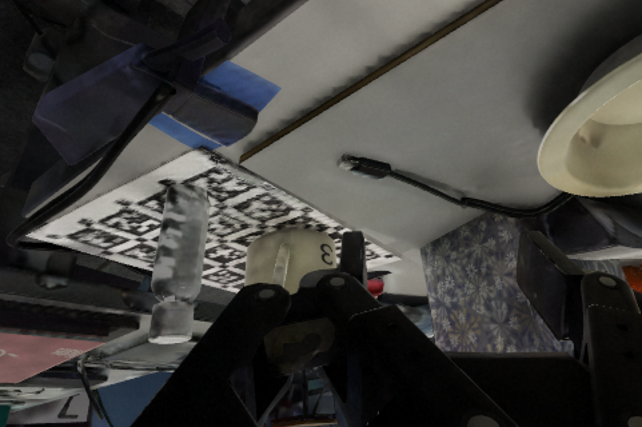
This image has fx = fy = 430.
The estimated width of the small bottle seen at (x=178, y=226) is 32 mm.
Measured along its longest side, the small bottle seen at (x=178, y=226) is about 80 mm.
